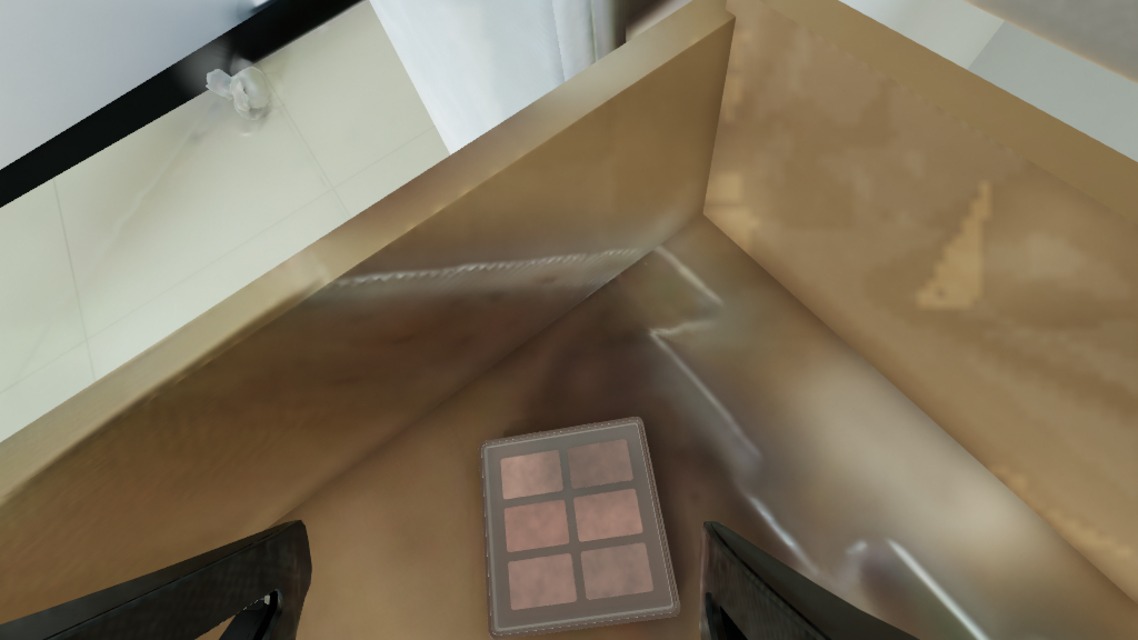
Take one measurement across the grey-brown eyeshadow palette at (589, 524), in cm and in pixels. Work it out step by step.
Real size ~ 5.6 cm
Opposite edges: (483, 539), (662, 515)
Size in pixels = sqrt((662 - 483)**2 + (539 - 515)**2) = 181 px
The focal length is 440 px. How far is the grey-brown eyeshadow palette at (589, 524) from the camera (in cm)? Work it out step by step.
Distance = focal length * real size / size in pixels = 440 * 5.6 / 181 = 13.6 cm
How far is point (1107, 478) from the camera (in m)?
0.11
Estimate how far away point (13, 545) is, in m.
0.10
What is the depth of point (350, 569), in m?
0.15
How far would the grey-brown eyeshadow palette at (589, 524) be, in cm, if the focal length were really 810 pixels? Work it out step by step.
Distance = focal length * real size / size in pixels = 810 * 5.6 / 181 = 25.1 cm
